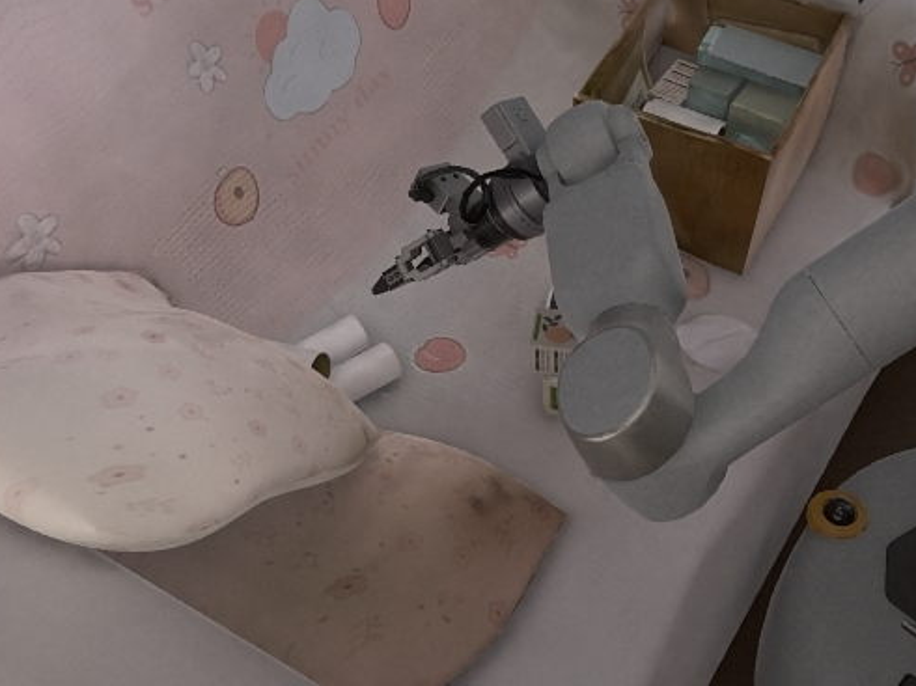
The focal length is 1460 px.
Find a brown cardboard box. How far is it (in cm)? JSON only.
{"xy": [743, 202], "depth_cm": 170.5}
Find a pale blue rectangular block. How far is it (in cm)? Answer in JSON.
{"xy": [734, 40], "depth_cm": 188.6}
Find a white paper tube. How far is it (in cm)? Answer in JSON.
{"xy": [357, 381], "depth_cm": 161.8}
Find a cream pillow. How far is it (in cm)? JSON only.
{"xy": [13, 401], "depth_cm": 125.1}
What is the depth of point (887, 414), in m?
2.165
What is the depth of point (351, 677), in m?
1.343
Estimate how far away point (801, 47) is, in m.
1.882
